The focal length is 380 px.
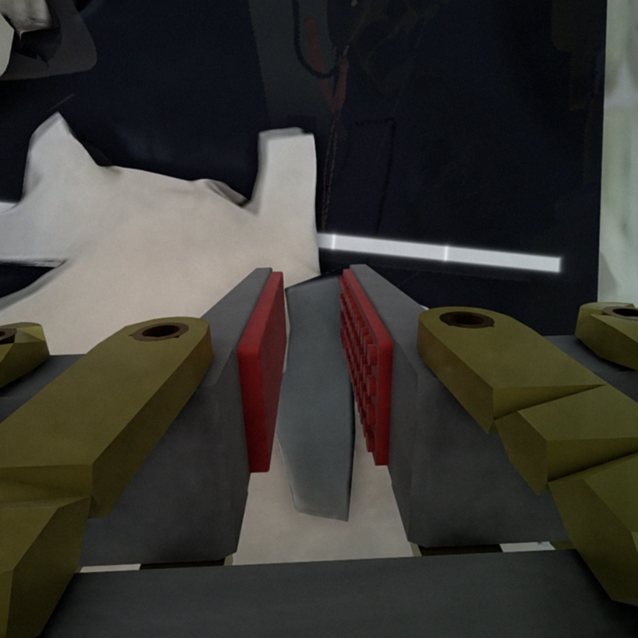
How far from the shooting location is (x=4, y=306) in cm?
13.6

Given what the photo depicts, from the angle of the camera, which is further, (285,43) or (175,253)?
(285,43)

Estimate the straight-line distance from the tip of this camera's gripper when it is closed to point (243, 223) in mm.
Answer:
49

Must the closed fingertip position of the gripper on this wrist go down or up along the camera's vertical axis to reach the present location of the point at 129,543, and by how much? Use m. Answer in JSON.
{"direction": "down", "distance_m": 0.030}

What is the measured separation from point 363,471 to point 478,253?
94 mm

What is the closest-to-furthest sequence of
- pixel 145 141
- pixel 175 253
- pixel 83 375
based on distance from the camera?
pixel 83 375
pixel 175 253
pixel 145 141

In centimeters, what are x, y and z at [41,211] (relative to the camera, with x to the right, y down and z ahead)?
(-9.9, -3.8, 13.3)

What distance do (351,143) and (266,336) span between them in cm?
11.7

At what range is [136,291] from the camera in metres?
0.125

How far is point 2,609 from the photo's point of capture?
1.5 centimetres

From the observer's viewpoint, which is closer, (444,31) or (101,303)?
(101,303)

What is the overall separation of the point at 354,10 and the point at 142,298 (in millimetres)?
143

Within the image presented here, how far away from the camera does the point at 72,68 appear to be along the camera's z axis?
150 millimetres

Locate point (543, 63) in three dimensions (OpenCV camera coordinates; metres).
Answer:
(0.092, -0.104, 0.154)

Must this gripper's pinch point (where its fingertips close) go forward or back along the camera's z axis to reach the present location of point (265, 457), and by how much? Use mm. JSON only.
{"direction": "back", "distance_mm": 49}

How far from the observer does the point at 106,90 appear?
14.9 centimetres

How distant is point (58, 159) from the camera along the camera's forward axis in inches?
4.99

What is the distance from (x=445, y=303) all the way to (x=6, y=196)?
176 millimetres

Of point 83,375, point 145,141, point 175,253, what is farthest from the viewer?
point 145,141

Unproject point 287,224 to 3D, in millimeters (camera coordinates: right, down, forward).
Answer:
(-12, -35, 140)

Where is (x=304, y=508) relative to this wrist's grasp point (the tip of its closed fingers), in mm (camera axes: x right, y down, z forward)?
(-2, 58, 2)

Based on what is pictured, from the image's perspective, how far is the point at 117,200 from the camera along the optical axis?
130 mm

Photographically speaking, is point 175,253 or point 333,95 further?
point 333,95

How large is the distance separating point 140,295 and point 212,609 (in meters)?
0.122

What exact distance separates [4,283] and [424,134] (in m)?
0.174

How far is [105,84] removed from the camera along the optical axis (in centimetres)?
15.0

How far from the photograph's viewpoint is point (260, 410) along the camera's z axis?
5.5cm
